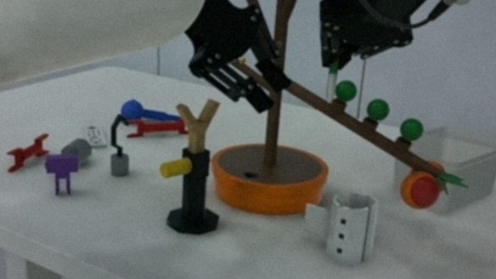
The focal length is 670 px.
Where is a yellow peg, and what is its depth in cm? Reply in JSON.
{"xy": [182, 166], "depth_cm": 64.3}
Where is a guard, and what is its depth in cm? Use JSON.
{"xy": [353, 233], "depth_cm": 60.6}
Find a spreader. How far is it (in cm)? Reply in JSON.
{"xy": [27, 153], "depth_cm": 80.4}
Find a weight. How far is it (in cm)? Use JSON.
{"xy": [121, 171], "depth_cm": 78.6}
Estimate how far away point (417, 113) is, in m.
1.00
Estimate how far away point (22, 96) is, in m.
1.09
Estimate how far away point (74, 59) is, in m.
0.30
